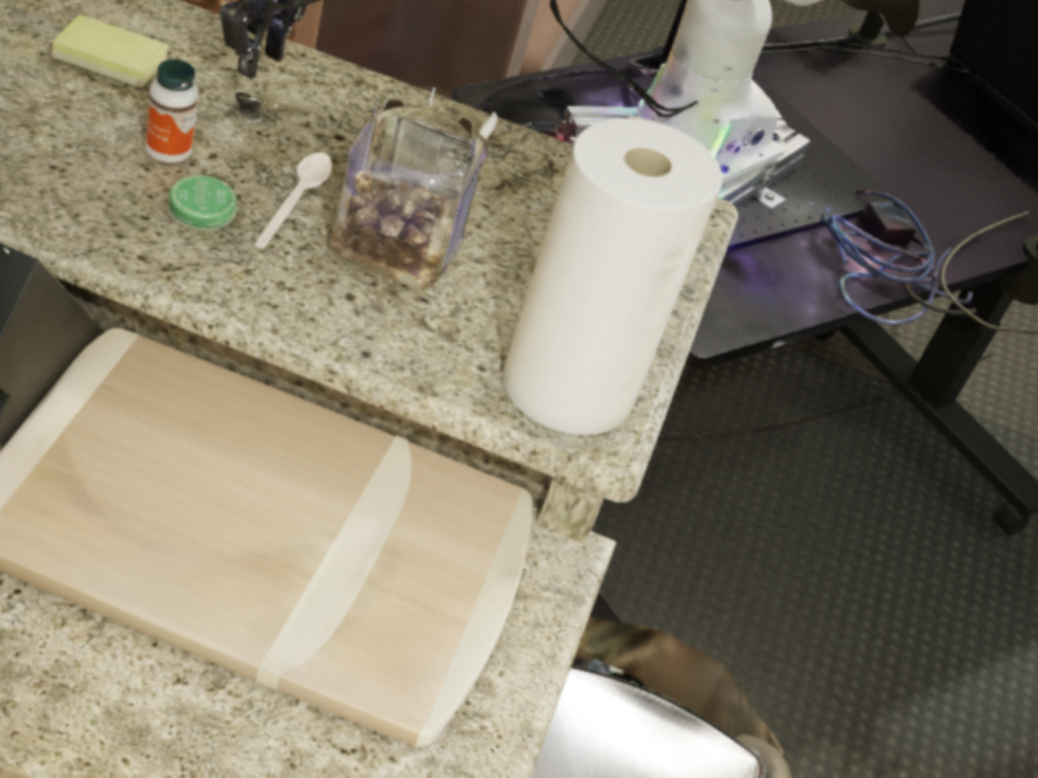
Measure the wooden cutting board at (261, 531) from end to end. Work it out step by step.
Real size ≈ 49.8 cm
Edges: (17, 429), (500, 631)
Size in the image = √((500 - 17)² + (631 - 429)²) = 524 px
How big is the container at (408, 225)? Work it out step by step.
Real size ≈ 19.9 cm
Edges: (383, 276), (434, 87)
Size in the image = √((434 - 383)² + (276 - 87)²) = 196 px
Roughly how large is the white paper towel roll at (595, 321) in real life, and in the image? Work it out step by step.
Real size ≈ 30.7 cm
Edges: (559, 430), (661, 123)
Size in the image = √((661 - 559)² + (430 - 123)²) = 324 px
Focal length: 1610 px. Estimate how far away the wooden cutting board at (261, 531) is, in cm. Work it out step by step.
Distance = focal length · real size / size in the image = 1610 · 49.8 / 524 = 153.0 cm
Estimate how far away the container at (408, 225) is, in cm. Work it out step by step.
Distance = focal length · real size / size in the image = 1610 · 19.9 / 196 = 163.5 cm
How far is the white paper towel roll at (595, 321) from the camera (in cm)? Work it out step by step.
Distance = focal length · real size / size in the image = 1610 · 30.7 / 324 = 152.6 cm
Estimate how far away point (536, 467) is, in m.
1.54
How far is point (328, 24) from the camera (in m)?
2.89
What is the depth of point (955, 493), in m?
3.01
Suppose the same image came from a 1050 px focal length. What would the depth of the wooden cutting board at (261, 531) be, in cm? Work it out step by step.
Distance = focal length · real size / size in the image = 1050 · 49.8 / 524 = 99.8 cm
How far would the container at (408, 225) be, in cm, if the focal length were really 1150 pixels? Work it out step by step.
Distance = focal length · real size / size in the image = 1150 · 19.9 / 196 = 116.8 cm
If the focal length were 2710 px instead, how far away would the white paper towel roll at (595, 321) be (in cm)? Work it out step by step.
Distance = focal length · real size / size in the image = 2710 · 30.7 / 324 = 256.8 cm
